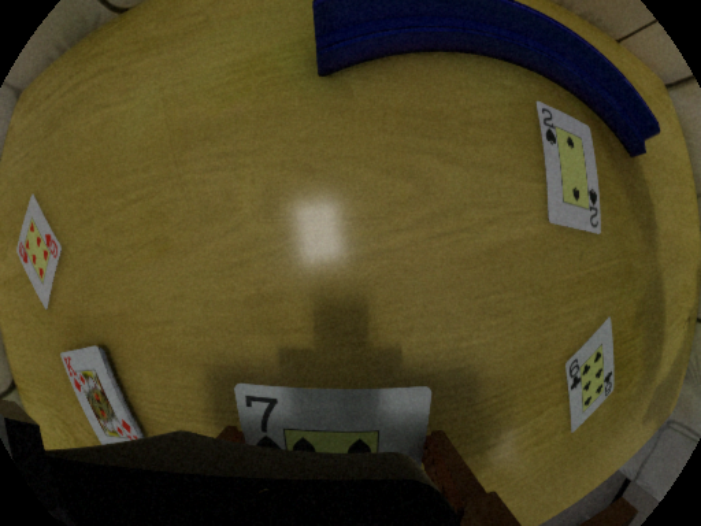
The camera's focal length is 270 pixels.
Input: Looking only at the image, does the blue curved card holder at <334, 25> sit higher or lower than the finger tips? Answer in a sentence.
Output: The blue curved card holder at <334, 25> is higher in the image.
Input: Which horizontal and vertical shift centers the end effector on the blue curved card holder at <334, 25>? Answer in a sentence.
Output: Aiming the tool tip at the blue curved card holder at <334, 25> without moving forward requires 0.002 m left and 0.183 m up.
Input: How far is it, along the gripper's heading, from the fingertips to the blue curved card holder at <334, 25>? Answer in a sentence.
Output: The forward distance from the fingertips along the approach axis to the blue curved card holder at <334, 25> is 0.025 m.
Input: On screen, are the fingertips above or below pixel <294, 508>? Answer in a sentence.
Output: The fingertips appear above pixel <294, 508> in the photo.
